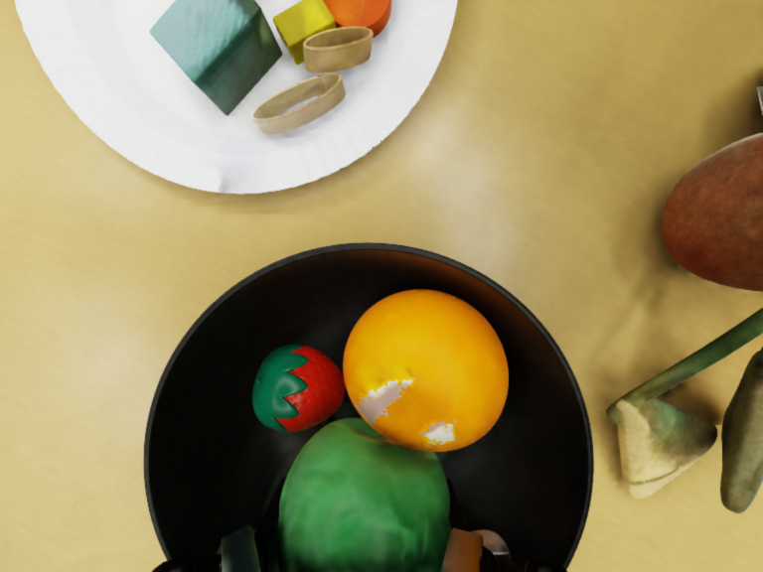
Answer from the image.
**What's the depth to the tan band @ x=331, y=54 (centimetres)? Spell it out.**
fifteen centimetres

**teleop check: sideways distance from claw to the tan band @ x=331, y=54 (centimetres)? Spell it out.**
left by two centimetres

